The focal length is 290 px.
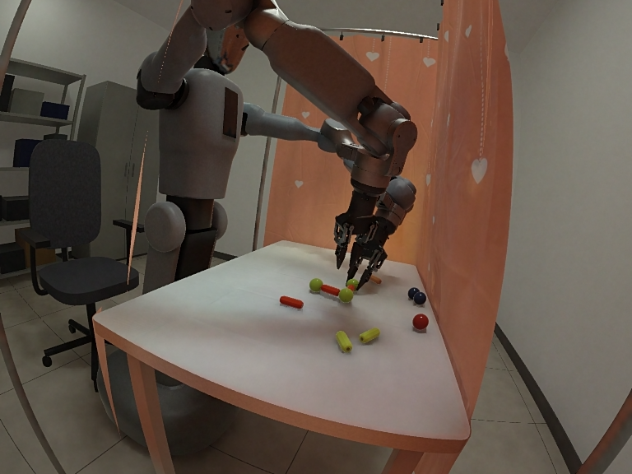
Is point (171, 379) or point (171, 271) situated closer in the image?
point (171, 271)

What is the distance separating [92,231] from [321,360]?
60.67 inches

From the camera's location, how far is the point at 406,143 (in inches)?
17.76

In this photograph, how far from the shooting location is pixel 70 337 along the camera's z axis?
1231 mm

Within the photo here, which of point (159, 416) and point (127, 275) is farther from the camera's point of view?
point (127, 275)

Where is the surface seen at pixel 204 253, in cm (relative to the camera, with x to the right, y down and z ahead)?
(-35.4, 5.1, 88.7)

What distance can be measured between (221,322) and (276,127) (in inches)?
28.43

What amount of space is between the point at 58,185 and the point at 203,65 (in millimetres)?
1051

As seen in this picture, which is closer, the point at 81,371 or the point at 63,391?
the point at 63,391

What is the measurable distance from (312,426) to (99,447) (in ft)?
3.43

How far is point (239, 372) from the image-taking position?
355mm

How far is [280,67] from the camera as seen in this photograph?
39.8cm

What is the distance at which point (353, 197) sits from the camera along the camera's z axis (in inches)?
21.50

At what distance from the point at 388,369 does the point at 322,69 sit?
18.59 inches

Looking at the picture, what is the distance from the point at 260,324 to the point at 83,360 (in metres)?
1.36

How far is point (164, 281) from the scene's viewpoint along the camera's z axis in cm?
78.7

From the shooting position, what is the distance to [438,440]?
26.3 cm

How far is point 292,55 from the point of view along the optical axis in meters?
0.39

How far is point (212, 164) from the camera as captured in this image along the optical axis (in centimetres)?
76.3

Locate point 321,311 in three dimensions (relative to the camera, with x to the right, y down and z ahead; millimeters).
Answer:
(11, 156, 604)

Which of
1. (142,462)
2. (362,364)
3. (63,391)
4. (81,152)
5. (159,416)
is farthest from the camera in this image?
(81,152)

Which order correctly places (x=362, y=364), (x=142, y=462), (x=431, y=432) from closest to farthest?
(x=431, y=432) → (x=362, y=364) → (x=142, y=462)

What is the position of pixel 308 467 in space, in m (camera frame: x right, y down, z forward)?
(-0.029, 0.864, 0.870)
